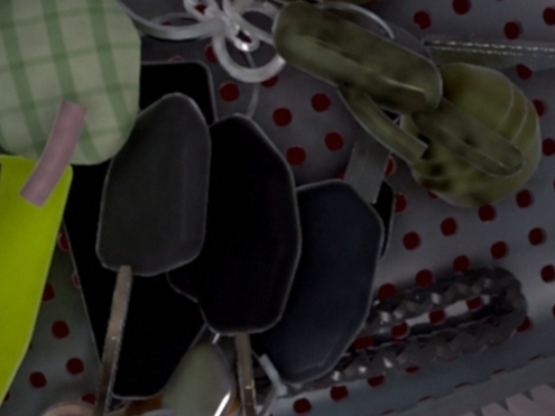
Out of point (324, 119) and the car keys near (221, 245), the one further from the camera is point (324, 119).
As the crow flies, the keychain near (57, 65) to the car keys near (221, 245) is 1.7 inches.
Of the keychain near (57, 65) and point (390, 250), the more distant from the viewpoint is point (390, 250).
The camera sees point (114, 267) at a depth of 4.9 inches.
